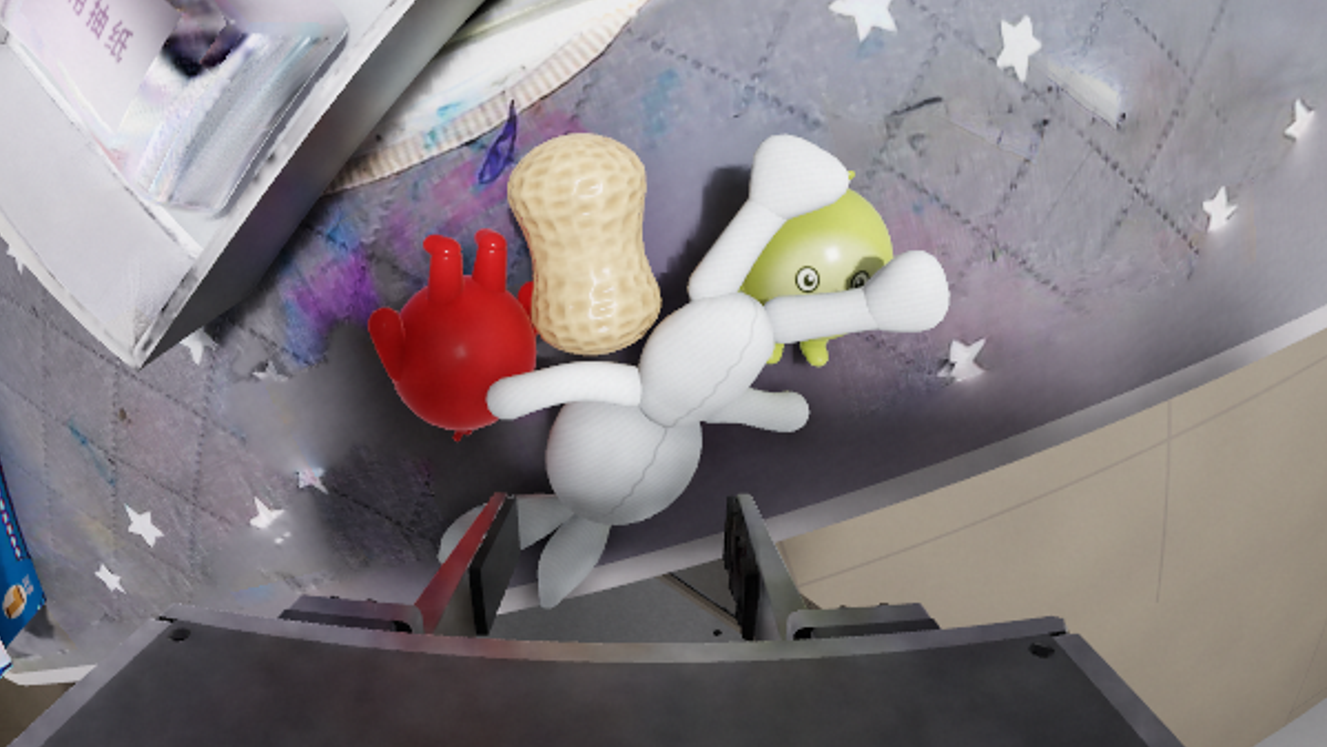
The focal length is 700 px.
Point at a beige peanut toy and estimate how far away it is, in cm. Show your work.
Pixel: (581, 251)
Edges: (570, 135), (597, 354)
Span in the image = √((597 − 570)² + (354 − 135)²) = 221 px
True span ≈ 6.7 cm
Depth = focal length × true span ÷ span in the image = 700 × 6.7 ÷ 221 = 21.2 cm
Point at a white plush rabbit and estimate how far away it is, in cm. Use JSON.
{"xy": [636, 453], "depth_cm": 21.3}
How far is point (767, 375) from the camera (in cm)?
26.0
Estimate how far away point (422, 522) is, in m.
0.289
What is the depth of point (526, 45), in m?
0.211
